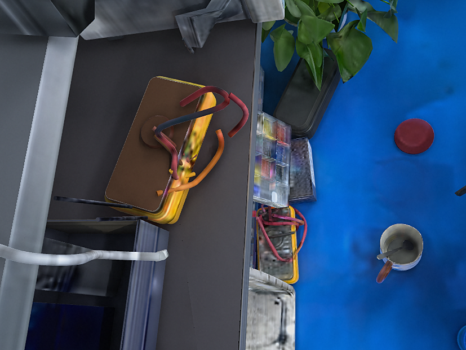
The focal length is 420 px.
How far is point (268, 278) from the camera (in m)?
0.75
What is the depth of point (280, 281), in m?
0.82
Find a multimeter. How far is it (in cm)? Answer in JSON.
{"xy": [156, 139], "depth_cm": 49.3}
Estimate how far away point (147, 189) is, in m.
0.50
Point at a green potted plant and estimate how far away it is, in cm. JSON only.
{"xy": [349, 53], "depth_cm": 91.7}
